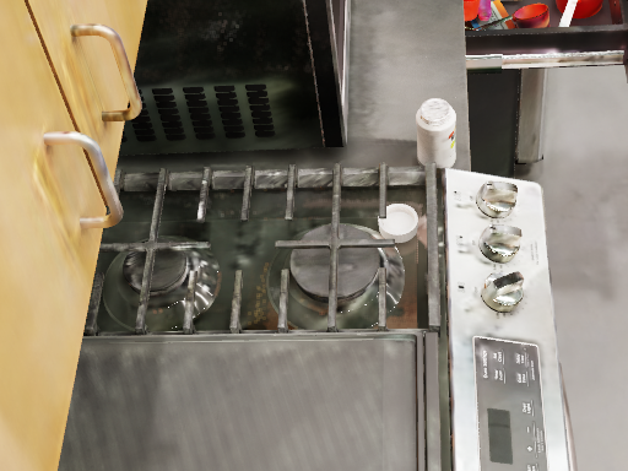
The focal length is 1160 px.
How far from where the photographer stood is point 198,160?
64.87 inches

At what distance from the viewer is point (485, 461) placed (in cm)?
125.3

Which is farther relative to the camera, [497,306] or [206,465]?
[497,306]

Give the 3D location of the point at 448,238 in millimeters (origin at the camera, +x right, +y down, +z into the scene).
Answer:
(166, 4, 1426)

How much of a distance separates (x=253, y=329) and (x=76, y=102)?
1.983 ft

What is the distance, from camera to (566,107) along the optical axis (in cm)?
276.8

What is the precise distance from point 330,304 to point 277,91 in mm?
323

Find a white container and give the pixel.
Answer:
[432,119]

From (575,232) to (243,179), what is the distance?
1.240 meters

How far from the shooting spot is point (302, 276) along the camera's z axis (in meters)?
1.424

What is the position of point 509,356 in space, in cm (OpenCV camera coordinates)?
(22.7, 14.0, 134.0)

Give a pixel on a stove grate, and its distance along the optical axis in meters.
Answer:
(189, 183), 1.514 meters

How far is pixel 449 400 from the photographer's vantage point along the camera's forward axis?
4.326 feet

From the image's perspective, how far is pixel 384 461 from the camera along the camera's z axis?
4.063 feet

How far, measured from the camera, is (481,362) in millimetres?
1327

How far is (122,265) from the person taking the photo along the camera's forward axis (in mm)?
1482

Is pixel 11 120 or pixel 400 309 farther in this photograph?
pixel 400 309

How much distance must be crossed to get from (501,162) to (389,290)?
120.9 cm

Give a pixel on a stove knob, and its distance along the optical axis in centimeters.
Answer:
[509, 287], 136.1 centimeters

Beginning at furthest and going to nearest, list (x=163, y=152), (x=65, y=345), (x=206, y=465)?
(x=163, y=152), (x=206, y=465), (x=65, y=345)
